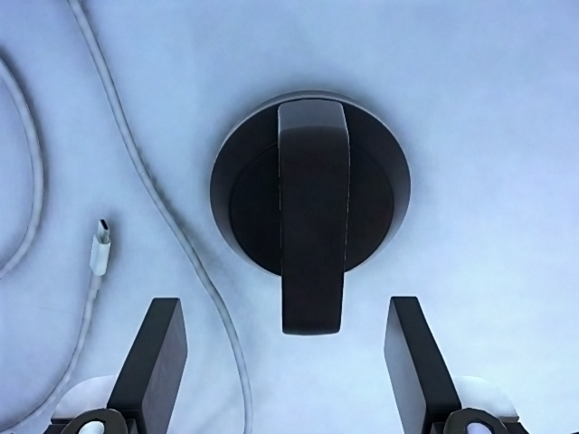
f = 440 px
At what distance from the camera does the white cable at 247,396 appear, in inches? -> 7.6 inches
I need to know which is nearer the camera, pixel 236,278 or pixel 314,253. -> pixel 314,253
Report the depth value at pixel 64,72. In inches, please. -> 6.3 inches
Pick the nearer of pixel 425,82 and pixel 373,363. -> pixel 425,82
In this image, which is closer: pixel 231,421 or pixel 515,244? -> pixel 515,244
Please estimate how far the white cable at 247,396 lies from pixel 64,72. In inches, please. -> 5.9 inches
